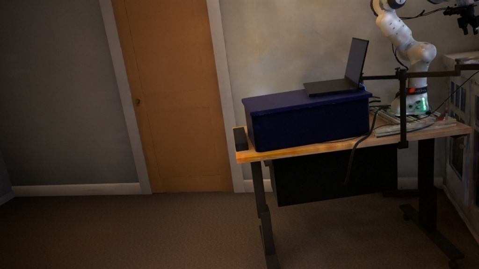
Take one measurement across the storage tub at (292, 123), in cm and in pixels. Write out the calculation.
True size ≈ 64.0 cm
Edge pixels: (247, 126), (369, 107)
Apparent size = √((369 − 247)² + (126 − 107)²) = 123 px
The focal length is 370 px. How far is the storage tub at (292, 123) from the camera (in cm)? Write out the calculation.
Depth = focal length × true size / apparent size = 370 × 64.0 / 123 = 192.5 cm
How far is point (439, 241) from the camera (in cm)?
218.6
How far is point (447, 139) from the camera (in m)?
2.84
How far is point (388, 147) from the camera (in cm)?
204.8
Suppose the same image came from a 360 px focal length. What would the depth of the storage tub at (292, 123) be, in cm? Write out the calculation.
Depth = focal length × true size / apparent size = 360 × 64.0 / 123 = 187.3 cm
